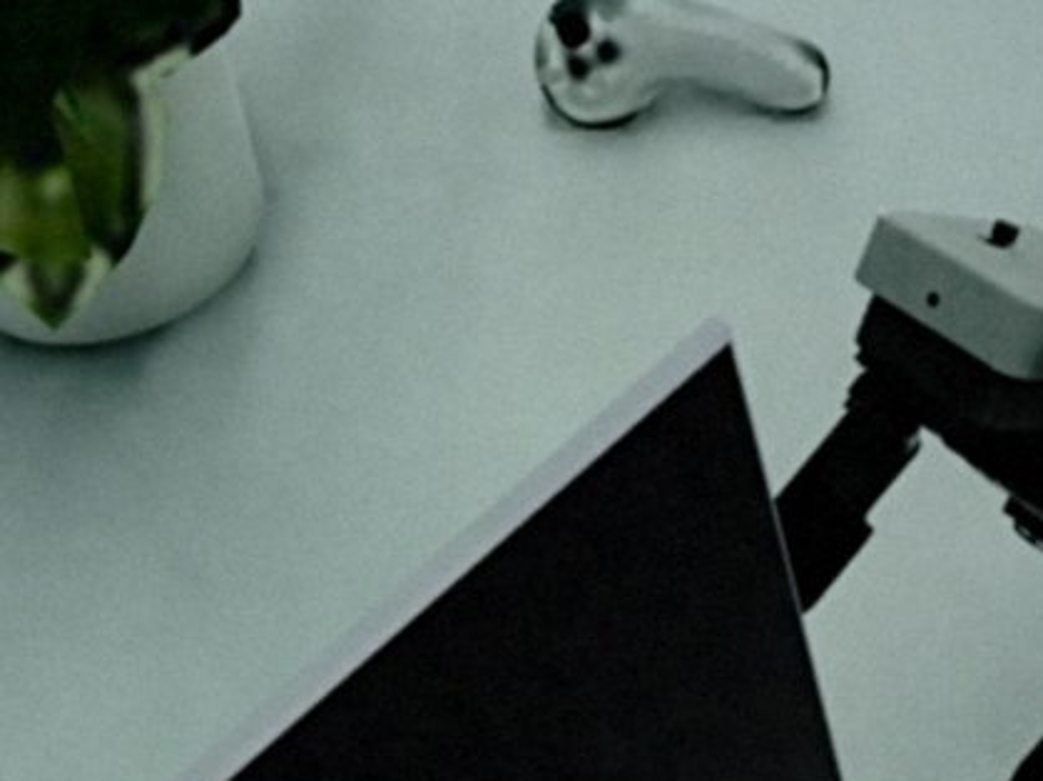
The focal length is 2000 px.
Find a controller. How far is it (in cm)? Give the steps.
Pixel: (638, 46)
Opposite edges: (535, 60), (803, 39)
Size in pixels = sqrt((803 - 535)^2 + (60 - 39)^2) = 269 px
Real size: about 11.6 cm
Depth = focal length * real size / size in pixels = 2000 * 11.6 / 269 = 86.2 cm
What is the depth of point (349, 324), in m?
0.825
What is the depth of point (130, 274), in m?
0.813
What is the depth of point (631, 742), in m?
0.462
